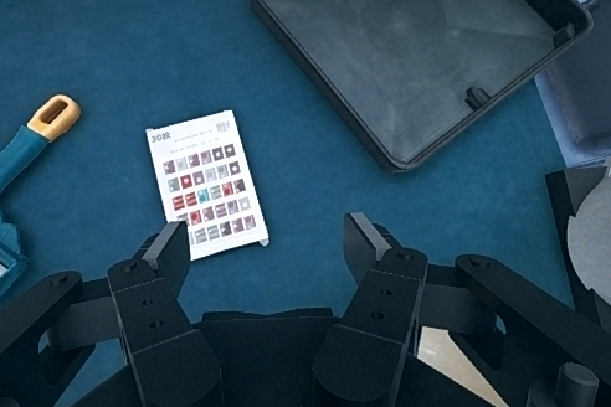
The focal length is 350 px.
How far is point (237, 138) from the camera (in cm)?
37.4
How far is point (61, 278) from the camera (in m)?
0.097
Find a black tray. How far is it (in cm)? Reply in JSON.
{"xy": [412, 67], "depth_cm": 40.3}
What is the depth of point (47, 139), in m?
0.376
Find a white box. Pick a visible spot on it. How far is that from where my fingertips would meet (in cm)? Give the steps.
Where the fingertips would meet: at (266, 238), depth ≈ 15.0 cm
White box: at (217, 201), depth ≈ 36.2 cm
Forward = object depth − fingertip depth = 36.2 − 15.0 = 21.2 cm
Right of the fingertips ≈ -4.6 cm
Down from the fingertips ≈ -0.4 cm
Straight-line distance = √(forward² + right² + down²) = √(21.2² + (-4.6)² + (-0.4)²) = 21.7 cm
